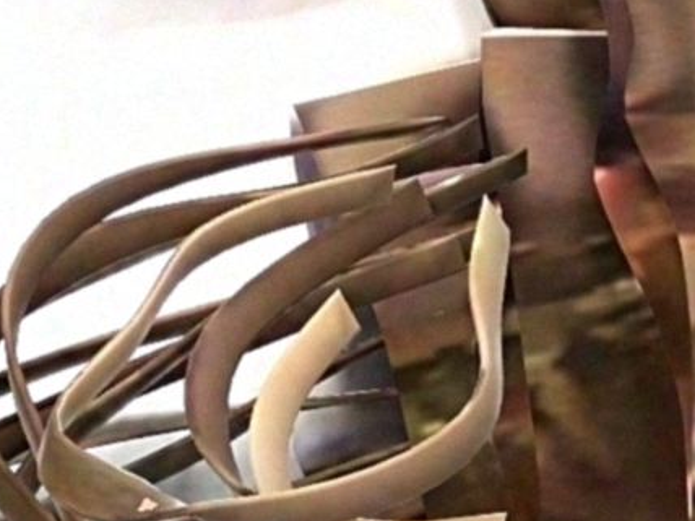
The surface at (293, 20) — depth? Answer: 181 cm.
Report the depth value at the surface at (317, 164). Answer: 171 cm.
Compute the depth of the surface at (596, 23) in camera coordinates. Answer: 173 cm.
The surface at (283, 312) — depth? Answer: 153 cm.
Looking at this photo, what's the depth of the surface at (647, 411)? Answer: 150 cm.
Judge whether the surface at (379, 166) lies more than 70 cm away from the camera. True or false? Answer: True.
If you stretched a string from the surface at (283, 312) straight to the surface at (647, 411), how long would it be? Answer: 12 cm.
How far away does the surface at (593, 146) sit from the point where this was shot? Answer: 163 cm.
